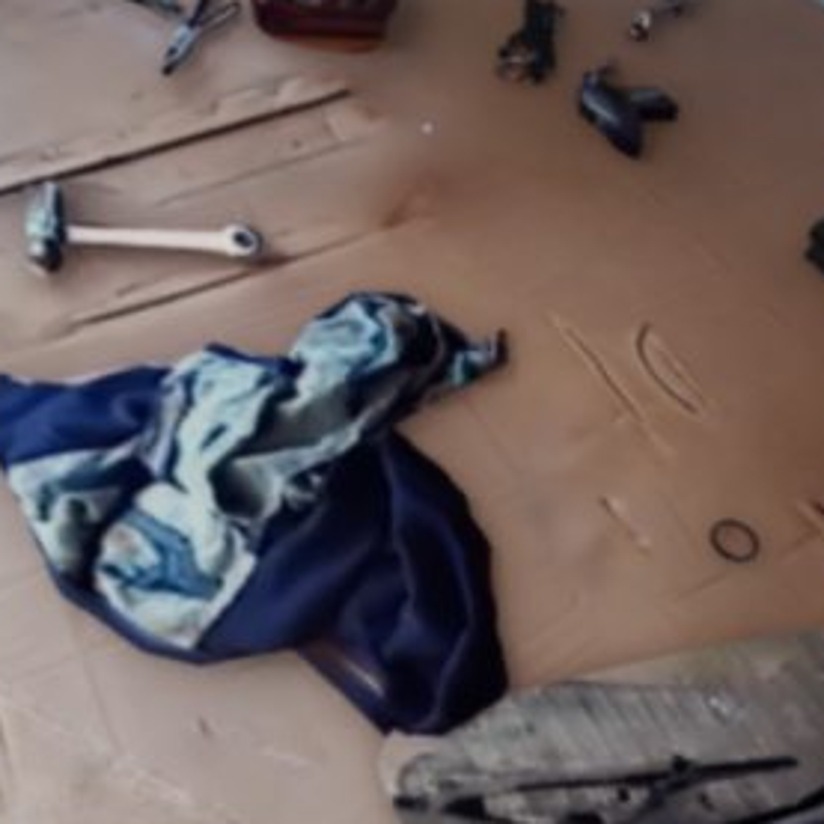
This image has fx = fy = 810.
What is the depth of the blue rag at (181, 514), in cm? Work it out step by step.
Actual size ≈ 28.6 cm
Edge pixels: (23, 514), (469, 514)
Size in the image = 469 - 23 = 446 px
Distance from the camera = focal length · actual size / size in the image = 810 · 28.6 / 446 = 51.9 cm
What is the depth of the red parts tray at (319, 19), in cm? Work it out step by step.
Actual size ≈ 15.5 cm
Edge pixels: (249, 0), (397, 0)
Size in the image = 397 - 249 = 148 px
Distance from the camera = focal length · actual size / size in the image = 810 · 15.5 / 148 = 84.8 cm
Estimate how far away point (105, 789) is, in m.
0.461
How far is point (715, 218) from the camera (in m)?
0.773
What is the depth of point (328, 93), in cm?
82.8
